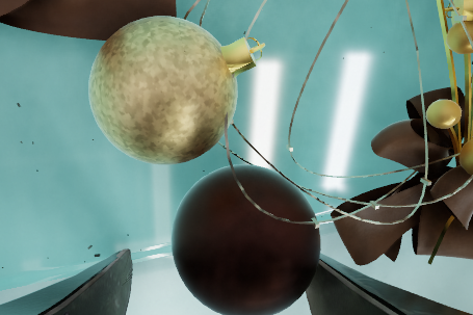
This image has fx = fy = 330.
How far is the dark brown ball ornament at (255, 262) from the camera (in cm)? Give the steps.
Real size ≈ 4.4 cm
Edges: (177, 208), (302, 295)
Apparent size = √((302 - 177)² + (295 - 208)²) = 152 px
Depth = focal length × real size / apparent size = 330 × 4.4 / 152 = 9.6 cm
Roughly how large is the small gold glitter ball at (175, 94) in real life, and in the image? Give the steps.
Real size ≈ 3.6 cm
Edges: (90, 71), (235, 110)
Apparent size = √((235 - 90)² + (110 - 71)²) = 150 px
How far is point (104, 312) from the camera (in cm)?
10.0
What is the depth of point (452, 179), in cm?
11.6
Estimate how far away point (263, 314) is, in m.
0.095
